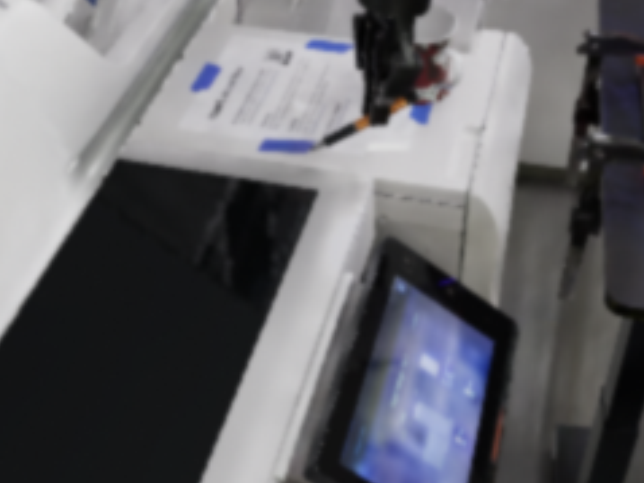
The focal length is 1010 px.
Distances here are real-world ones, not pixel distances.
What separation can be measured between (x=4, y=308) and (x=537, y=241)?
6.720ft

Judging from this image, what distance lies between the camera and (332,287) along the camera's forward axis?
1.013 metres

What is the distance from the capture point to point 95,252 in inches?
41.68

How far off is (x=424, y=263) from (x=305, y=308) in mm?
129

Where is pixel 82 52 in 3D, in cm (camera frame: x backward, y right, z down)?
(-69.5, -16.2, -12.8)

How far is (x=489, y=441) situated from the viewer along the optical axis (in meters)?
0.937

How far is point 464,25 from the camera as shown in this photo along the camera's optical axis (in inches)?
58.30

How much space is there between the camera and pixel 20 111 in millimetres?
639

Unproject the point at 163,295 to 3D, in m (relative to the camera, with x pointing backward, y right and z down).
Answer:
(-1.011, -0.158, 0.054)

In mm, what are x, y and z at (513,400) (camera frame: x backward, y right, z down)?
(-2154, 412, 342)

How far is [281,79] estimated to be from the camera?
1307mm

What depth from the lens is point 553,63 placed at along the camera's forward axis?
2.376 metres

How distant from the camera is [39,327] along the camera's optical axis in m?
0.984

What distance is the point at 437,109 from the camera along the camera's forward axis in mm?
1254
